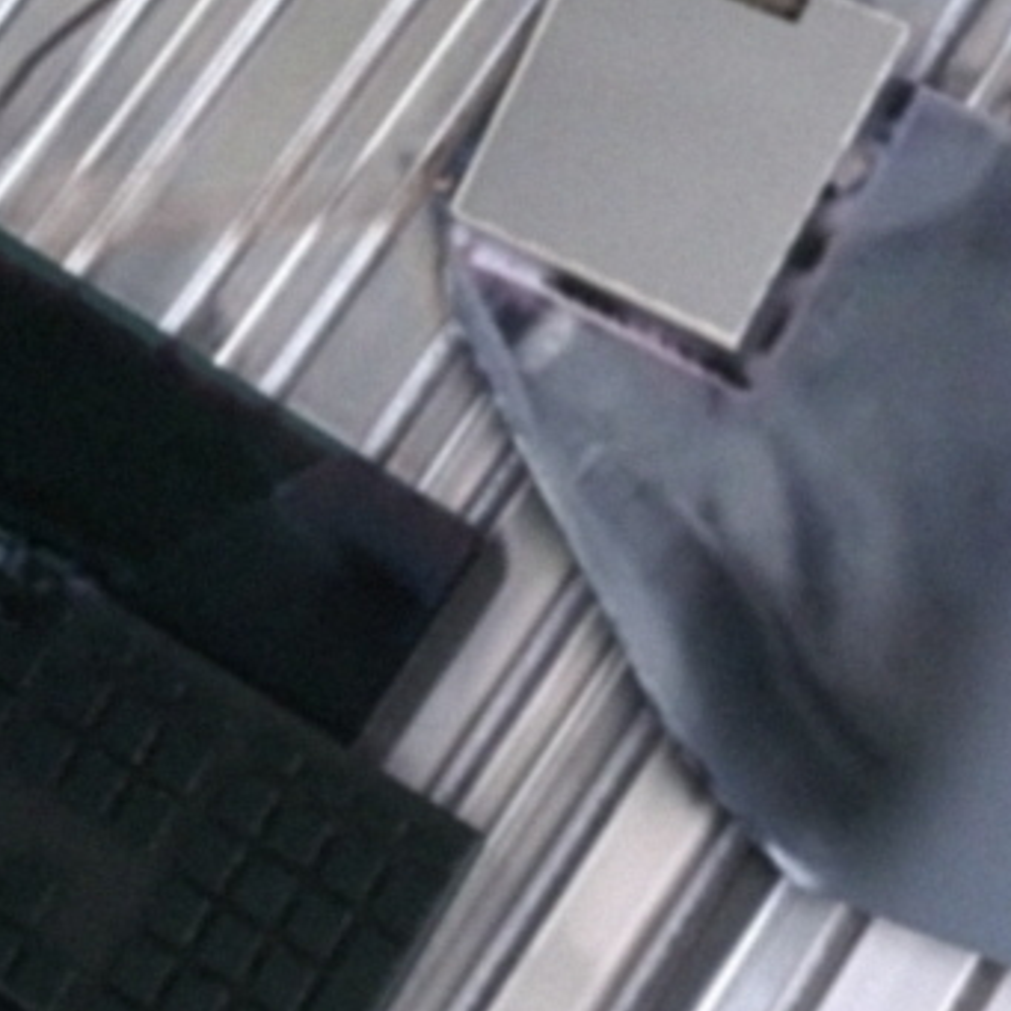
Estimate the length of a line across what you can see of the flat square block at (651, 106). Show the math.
Physical size ≈ 10.8 cm
Endpoints: (528, 47), (822, 189)
Apparent size = √((822 − 528)² + (189 − 47)²) = 326 px
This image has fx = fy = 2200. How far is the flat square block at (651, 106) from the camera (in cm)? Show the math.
Depth = focal length × physical size / apparent size = 2200 × 10.8 / 326 = 72.9 cm
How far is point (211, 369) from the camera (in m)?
0.718
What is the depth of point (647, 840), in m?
0.667
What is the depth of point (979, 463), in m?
0.677
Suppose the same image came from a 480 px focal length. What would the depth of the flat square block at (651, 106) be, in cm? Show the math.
Depth = focal length × physical size / apparent size = 480 × 10.8 / 326 = 15.9 cm
